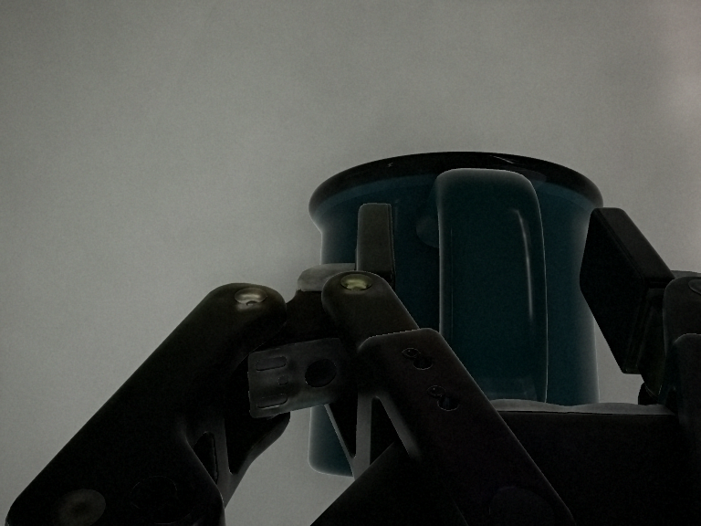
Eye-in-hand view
camera to the surface at (400, 283) distance pls
In m, please. The camera is 0.205m from the surface at (400, 283).
camera to the surface at (414, 151) distance pls
In m, please. The camera is 0.319m from the surface at (414, 151).
camera to the surface at (580, 416) distance pls
In m, please. The camera is 0.095m from the surface at (580, 416).
camera to the surface at (220, 329) distance pls
In m, please. The camera is 0.109m from the surface at (220, 329).
camera to the surface at (542, 175) distance pls
In m, please. The camera is 0.208m from the surface at (542, 175).
camera to the surface at (57, 383) distance pls
In m, please. The camera is 0.290m from the surface at (57, 383).
